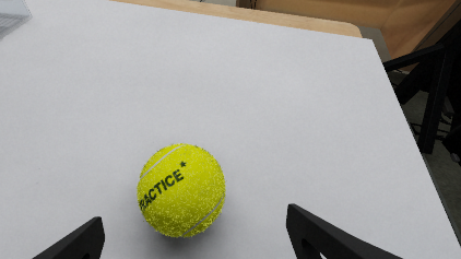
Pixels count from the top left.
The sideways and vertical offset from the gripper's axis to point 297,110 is 128 millimetres right and 7 millimetres up.
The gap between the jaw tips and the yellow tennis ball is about 31 millimetres.
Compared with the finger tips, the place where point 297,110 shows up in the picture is higher.
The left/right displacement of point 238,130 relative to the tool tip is 51 millimetres right.
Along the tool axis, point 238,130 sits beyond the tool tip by 137 millimetres.
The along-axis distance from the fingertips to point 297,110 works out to 160 millimetres.
